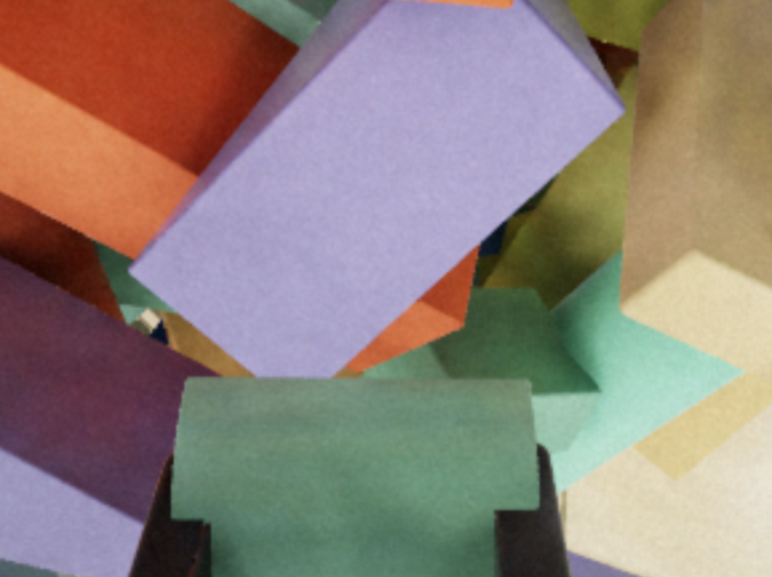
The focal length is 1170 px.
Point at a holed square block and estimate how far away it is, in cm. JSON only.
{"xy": [711, 241], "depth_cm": 19.0}
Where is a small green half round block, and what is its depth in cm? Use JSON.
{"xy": [375, 482], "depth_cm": 11.4}
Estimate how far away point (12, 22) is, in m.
0.180
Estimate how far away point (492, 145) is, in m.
0.176
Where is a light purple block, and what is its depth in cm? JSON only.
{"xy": [292, 281], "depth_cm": 18.6}
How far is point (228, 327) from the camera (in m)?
0.190
